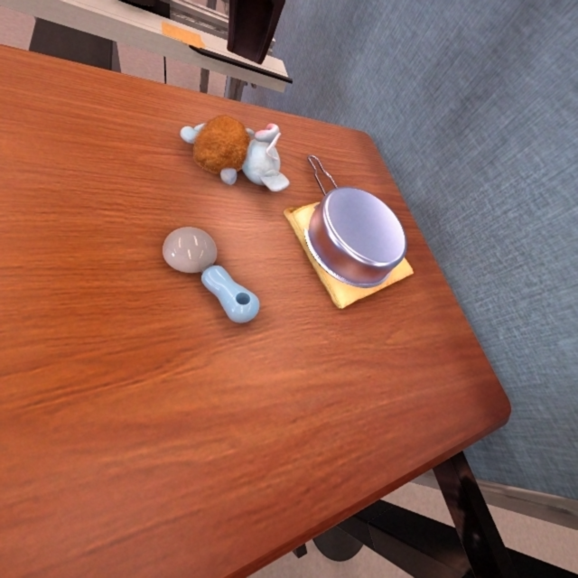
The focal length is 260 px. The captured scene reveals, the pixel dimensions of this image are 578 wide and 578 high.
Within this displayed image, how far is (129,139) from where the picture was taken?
0.214 metres

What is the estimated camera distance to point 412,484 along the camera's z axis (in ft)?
2.660

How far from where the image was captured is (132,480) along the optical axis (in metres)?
0.125

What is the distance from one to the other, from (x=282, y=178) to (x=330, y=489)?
0.755ft

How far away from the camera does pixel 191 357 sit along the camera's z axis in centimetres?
15.8

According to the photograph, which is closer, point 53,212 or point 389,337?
point 53,212

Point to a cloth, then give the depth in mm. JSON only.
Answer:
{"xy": [349, 293], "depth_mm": 217}

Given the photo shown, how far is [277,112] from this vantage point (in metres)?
0.312

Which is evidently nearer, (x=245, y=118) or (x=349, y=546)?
(x=245, y=118)

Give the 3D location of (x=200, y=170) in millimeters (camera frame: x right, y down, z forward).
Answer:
(-79, -105, 227)

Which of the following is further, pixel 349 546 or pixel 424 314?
pixel 349 546

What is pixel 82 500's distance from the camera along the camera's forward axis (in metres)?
0.116

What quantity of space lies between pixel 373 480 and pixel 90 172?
289 mm

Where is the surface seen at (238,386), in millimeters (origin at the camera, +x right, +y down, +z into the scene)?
(-31, 61, 160)

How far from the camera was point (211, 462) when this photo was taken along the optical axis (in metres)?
0.139

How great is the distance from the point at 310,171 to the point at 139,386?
0.841 ft

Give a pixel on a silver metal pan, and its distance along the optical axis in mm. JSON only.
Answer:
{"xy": [368, 255], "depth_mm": 206}

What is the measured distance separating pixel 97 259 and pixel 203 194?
3.74 inches

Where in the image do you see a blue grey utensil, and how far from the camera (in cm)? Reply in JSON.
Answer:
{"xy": [194, 248], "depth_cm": 17.0}

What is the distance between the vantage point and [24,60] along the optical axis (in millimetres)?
211
